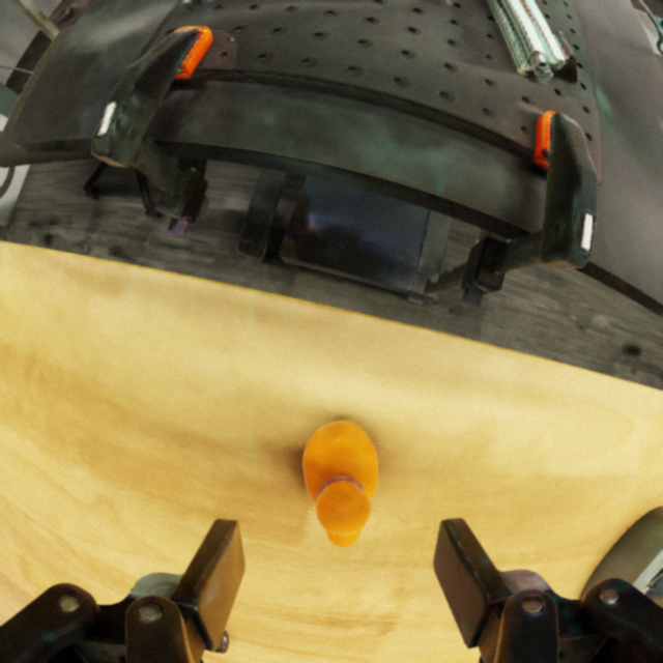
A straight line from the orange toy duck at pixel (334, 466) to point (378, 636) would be 0.173 meters long.
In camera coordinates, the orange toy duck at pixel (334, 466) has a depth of 0.141 meters.
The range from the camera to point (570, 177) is 0.114 meters.
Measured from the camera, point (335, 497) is 0.118 meters away.
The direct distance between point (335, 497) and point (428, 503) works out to 0.081 meters.
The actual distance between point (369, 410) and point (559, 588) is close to 0.248 meters.
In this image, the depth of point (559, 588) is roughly 0.172 meters.
